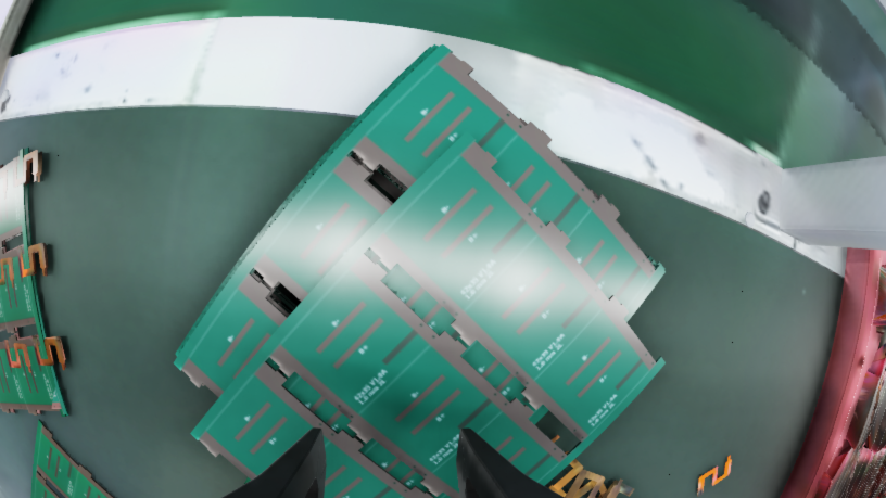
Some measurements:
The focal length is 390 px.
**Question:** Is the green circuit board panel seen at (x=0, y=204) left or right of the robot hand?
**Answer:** left

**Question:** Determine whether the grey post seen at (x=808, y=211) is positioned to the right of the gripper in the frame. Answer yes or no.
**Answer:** yes

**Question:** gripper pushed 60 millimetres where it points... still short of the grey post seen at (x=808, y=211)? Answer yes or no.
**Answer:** no

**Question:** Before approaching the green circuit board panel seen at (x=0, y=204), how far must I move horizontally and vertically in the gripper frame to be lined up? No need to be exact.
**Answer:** left by 23 centimetres, up by 8 centimetres

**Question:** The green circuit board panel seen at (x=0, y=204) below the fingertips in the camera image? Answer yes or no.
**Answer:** no

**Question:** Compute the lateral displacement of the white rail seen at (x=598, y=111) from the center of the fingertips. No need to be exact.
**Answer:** right by 9 centimetres

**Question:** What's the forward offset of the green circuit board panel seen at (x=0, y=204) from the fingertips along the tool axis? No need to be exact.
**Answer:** 6 centimetres

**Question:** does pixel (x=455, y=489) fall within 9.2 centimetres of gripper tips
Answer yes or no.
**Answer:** yes

